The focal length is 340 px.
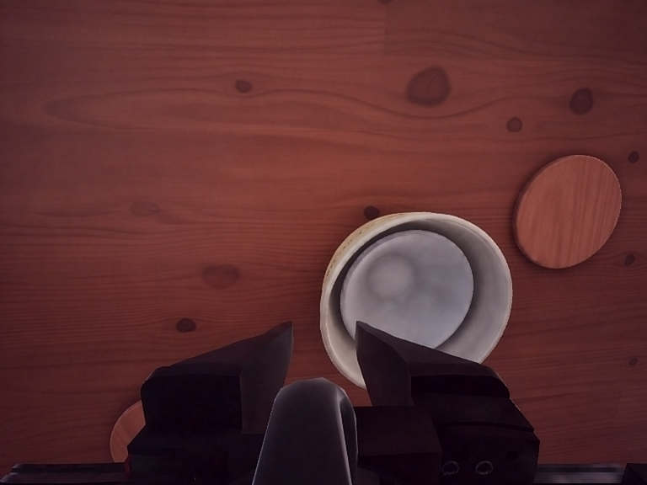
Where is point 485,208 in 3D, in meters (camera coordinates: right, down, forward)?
(0.121, -0.026, 0.252)

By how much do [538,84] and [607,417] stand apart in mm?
324

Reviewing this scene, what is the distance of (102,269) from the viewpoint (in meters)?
0.225

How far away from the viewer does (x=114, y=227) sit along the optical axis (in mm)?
219

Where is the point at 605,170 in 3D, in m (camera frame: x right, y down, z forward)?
(0.210, -0.054, 0.251)

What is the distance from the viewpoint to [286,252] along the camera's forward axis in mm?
240

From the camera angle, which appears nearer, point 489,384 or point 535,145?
point 489,384

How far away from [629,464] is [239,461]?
9.9 cm

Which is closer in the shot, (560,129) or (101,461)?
(560,129)

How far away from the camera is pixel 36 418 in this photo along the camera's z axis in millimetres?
247

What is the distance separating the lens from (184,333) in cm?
24.5

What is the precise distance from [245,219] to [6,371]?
0.198 metres

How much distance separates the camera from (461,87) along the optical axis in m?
0.226

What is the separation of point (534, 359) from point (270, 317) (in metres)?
0.236

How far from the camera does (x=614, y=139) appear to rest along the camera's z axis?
25.2 cm

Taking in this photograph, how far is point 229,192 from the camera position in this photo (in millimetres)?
223

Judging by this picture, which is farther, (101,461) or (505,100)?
(101,461)
